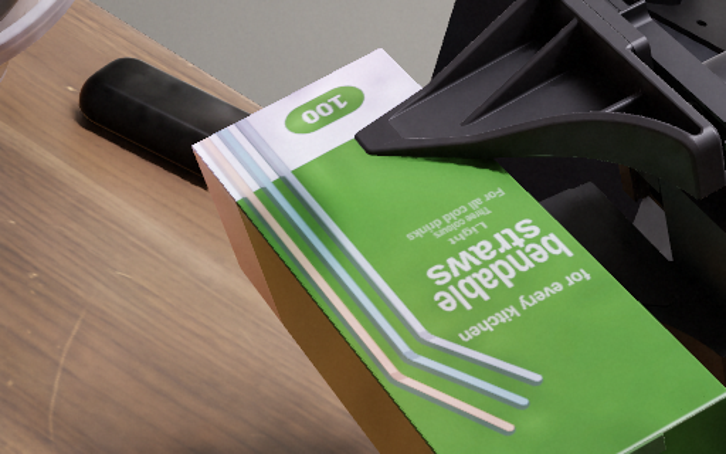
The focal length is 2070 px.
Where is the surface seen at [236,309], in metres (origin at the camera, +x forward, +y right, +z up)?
(0.817, -0.050, -0.033)

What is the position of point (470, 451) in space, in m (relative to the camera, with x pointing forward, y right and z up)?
(0.561, 0.029, -0.061)

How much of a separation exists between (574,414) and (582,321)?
3.5 cm

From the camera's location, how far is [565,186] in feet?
3.735

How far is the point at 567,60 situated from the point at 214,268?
9.03 inches

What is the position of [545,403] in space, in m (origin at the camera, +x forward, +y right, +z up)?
(0.568, 0.050, -0.048)

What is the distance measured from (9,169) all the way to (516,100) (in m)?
0.280

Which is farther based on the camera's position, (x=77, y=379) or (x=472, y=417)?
(x=77, y=379)

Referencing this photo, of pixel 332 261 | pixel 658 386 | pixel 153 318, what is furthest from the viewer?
pixel 153 318

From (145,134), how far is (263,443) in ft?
0.587

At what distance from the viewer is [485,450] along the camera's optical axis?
22.06 inches

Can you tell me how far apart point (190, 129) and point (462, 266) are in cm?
28.5

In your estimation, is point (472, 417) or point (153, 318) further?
point (153, 318)

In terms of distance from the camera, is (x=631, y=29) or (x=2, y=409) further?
(x=2, y=409)

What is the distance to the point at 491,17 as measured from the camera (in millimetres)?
1124

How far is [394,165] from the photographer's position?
0.653 m

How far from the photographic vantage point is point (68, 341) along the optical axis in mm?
778

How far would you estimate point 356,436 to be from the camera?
77.4cm

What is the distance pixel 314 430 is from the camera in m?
0.770

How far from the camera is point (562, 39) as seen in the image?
650 mm

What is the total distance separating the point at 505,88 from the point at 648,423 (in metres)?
0.139

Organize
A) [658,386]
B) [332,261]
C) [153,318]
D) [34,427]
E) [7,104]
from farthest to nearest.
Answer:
[7,104] > [153,318] > [34,427] > [332,261] > [658,386]

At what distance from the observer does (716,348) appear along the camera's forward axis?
0.652 metres
